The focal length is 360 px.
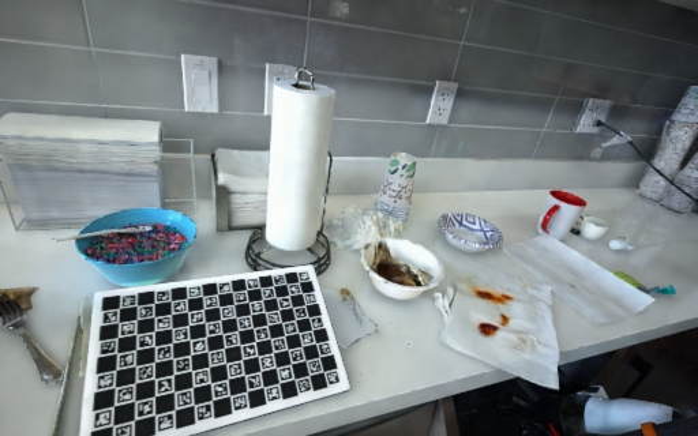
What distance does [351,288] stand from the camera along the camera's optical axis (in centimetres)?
66.7

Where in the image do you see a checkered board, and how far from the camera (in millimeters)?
(232, 357), 468 millimeters

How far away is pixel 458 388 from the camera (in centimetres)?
54.6

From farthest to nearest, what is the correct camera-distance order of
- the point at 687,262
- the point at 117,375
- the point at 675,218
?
the point at 675,218
the point at 687,262
the point at 117,375

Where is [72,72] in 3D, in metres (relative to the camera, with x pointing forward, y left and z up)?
(0.679, 0.516, 0.271)

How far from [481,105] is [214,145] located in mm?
731

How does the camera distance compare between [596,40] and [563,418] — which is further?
[596,40]

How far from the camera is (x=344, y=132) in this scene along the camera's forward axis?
93.1 centimetres

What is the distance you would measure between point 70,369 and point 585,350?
786 millimetres

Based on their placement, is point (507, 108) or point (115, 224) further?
point (507, 108)

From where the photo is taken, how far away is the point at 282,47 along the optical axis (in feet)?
2.559

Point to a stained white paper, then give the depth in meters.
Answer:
(506,318), 0.658 meters

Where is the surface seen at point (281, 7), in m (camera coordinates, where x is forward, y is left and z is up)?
(0.742, 0.138, 0.429)

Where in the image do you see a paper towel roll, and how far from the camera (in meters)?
[300,136], 0.561 meters

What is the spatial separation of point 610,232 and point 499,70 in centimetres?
56.7

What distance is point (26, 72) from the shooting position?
656 millimetres

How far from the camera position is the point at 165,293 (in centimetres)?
49.9

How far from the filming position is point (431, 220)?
0.951 metres

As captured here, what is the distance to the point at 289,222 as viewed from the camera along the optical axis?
0.637 meters

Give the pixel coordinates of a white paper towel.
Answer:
(571, 284)

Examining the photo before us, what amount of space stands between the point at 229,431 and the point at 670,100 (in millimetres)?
1700
